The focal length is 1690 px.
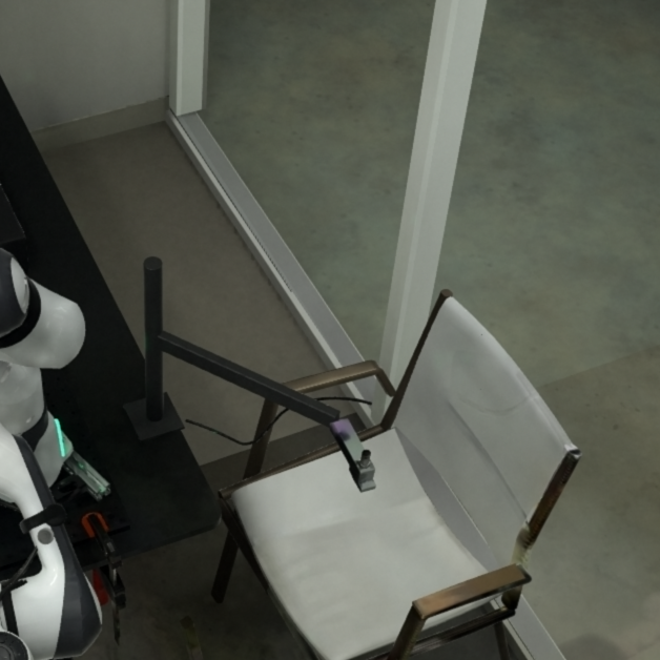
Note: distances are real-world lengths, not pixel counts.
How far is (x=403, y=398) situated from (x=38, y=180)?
0.803 meters

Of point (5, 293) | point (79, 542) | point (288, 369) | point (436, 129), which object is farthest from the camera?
point (288, 369)

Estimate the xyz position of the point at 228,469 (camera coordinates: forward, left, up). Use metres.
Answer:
(3.732, 0.225, -0.308)

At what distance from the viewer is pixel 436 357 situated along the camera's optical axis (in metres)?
3.119

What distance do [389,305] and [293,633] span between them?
80.7 cm

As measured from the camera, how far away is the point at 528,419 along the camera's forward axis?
9.614 ft

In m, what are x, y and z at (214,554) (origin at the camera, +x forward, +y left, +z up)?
(3.577, 0.244, -0.476)

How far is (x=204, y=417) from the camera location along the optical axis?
12.549ft

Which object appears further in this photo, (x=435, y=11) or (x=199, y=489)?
(x=435, y=11)

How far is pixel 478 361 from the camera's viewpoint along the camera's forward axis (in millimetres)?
3025

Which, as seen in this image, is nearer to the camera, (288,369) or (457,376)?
(457,376)

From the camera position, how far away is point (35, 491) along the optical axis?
1.911m

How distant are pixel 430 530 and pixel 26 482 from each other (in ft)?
4.549

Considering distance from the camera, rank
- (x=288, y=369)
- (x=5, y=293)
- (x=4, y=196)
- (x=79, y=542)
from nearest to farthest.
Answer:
1. (x=5, y=293)
2. (x=79, y=542)
3. (x=4, y=196)
4. (x=288, y=369)

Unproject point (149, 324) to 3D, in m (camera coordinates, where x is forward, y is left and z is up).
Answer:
(2.537, 0.271, 0.009)

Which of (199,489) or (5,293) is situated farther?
(199,489)

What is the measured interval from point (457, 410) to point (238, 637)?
72.4 centimetres

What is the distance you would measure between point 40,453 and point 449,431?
35.90 inches

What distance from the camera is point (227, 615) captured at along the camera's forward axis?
347.9 cm

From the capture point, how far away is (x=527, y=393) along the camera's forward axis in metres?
2.934

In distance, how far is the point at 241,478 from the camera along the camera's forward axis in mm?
3718

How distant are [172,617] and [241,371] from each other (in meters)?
1.099

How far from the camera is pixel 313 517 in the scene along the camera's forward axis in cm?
316.2
